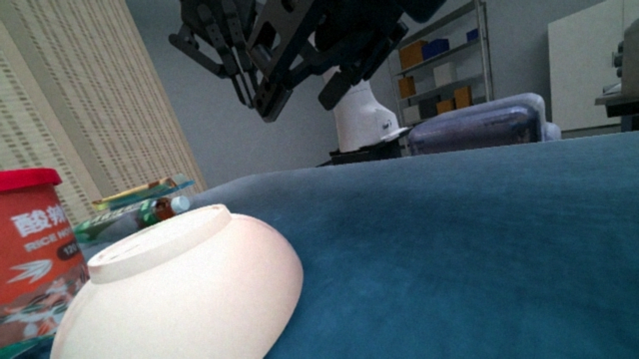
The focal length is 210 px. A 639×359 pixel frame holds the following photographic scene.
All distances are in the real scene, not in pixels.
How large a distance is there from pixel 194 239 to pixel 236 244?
1.8cm

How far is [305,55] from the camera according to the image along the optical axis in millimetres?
139

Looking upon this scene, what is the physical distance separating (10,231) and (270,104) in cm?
19.5

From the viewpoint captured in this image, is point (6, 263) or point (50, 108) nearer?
point (6, 263)

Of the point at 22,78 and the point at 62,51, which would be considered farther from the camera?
the point at 62,51

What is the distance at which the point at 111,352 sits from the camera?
0.229ft

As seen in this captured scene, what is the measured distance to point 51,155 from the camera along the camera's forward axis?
59.2 cm

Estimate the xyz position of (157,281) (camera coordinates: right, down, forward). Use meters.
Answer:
(-0.063, 0.040, 0.081)

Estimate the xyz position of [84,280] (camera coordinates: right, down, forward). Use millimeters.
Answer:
(-200, 86, 176)

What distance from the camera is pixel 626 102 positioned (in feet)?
0.757

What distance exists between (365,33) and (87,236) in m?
0.580

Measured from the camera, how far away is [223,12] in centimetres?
22.5

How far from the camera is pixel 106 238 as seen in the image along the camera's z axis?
16.05 inches

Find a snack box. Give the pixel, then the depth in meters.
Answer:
[98, 207], 0.417 meters

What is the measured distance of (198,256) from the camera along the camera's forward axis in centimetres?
9.0

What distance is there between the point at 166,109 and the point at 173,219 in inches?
46.27

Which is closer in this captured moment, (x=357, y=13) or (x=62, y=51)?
(x=357, y=13)

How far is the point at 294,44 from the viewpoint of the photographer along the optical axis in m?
0.111
